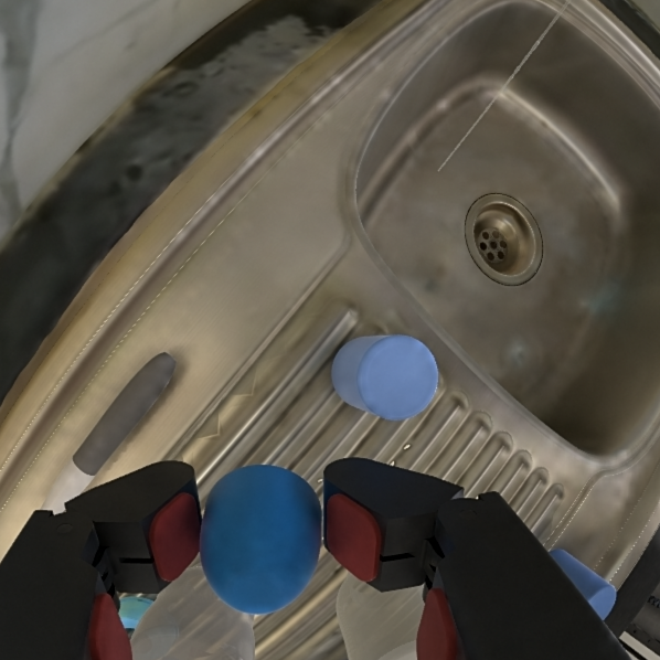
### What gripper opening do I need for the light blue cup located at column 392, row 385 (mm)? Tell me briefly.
Close to 35 mm.

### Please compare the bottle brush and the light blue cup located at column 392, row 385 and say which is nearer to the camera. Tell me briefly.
The light blue cup, by the look of it.

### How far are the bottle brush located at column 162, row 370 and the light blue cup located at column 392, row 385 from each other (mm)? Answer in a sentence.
They're about 120 mm apart.

